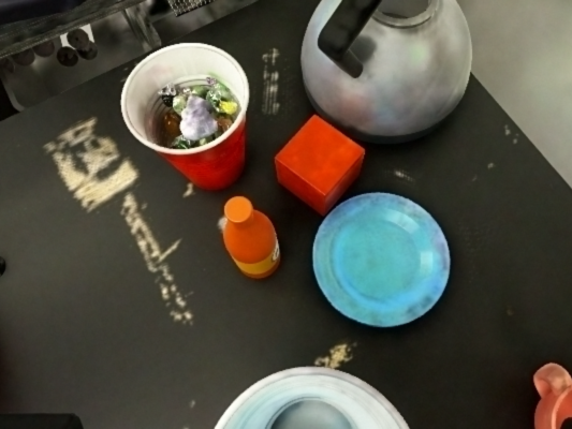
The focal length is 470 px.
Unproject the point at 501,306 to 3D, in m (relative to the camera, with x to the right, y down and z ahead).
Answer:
(0.156, 0.066, 0.333)

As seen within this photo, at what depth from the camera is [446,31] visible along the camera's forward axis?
31.9 cm

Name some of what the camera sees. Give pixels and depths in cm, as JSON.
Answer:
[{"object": "orange bottle", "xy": [259, 251], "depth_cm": 28.6}, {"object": "red cube", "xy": [318, 178], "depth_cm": 32.4}, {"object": "blue plate", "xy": [358, 272], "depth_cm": 33.7}]

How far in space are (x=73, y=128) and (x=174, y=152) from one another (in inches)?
6.65

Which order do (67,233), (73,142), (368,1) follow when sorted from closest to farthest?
1. (368,1)
2. (67,233)
3. (73,142)

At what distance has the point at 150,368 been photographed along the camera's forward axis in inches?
13.02

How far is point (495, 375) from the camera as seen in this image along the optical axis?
1.042 ft

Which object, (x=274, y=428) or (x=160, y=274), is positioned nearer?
(x=274, y=428)

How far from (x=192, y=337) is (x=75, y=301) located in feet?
0.300

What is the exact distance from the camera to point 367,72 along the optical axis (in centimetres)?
32.4

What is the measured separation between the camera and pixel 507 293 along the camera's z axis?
1.100 ft

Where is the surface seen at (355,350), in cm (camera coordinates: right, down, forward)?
(4.9, 9.6, 32.8)

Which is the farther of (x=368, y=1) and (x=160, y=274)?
(x=160, y=274)

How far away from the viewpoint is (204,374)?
12.89 inches

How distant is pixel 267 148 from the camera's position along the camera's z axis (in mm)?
382

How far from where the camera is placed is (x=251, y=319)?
33.8cm

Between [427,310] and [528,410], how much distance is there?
0.306 feet

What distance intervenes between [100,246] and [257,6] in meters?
0.252
